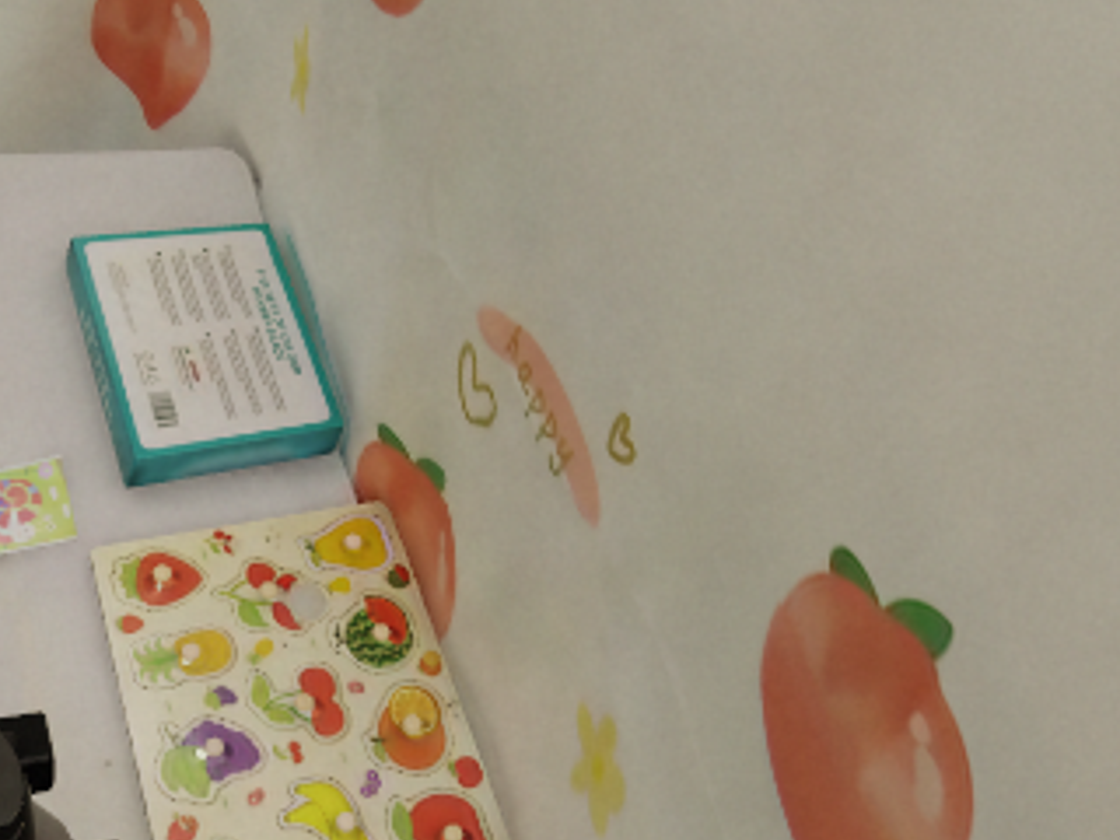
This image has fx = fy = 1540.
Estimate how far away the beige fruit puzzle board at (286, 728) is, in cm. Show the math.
Real size ≈ 20.9 cm
Endpoints: (137, 766), (454, 687)
Size in pixels = √((454 − 137)² + (766 − 687)²) = 327 px
Distance from the camera = focal length × real size / size in pixels = 1540 × 20.9 / 327 = 98.4 cm
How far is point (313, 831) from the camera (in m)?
0.94
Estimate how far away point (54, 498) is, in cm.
105.5
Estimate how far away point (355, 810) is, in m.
0.95
